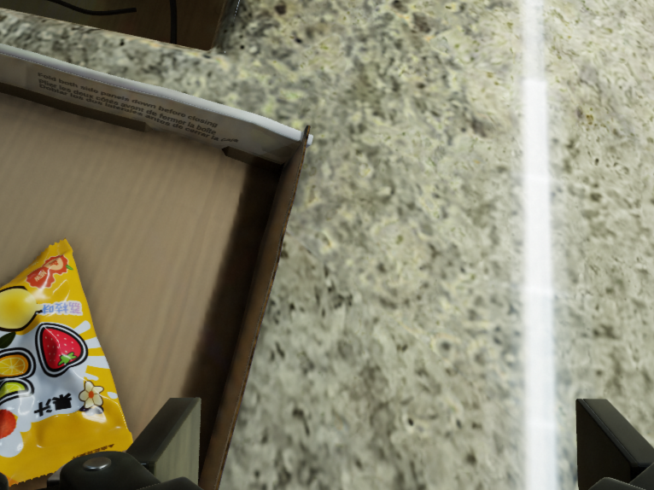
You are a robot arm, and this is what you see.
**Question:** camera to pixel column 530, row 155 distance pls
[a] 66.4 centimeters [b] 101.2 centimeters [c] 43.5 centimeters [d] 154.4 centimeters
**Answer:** c

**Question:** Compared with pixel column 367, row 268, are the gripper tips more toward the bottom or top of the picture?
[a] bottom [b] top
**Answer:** a

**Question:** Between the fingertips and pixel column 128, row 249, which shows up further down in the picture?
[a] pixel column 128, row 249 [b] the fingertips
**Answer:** b

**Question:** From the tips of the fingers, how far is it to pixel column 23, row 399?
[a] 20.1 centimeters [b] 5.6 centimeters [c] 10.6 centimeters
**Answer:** a

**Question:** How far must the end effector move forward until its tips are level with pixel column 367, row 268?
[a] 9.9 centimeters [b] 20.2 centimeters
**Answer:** b

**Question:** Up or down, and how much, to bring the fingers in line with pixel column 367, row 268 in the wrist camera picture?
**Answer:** up by 0.9 centimeters

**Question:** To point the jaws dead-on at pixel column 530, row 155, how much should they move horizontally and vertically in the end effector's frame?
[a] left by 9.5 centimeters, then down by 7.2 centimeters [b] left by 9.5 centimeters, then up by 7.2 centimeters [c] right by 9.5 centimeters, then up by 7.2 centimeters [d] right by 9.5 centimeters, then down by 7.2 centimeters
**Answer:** c

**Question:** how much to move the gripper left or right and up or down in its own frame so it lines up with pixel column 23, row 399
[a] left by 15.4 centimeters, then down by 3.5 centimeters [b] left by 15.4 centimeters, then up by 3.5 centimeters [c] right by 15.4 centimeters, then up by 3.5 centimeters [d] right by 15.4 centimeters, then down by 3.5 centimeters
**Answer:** a

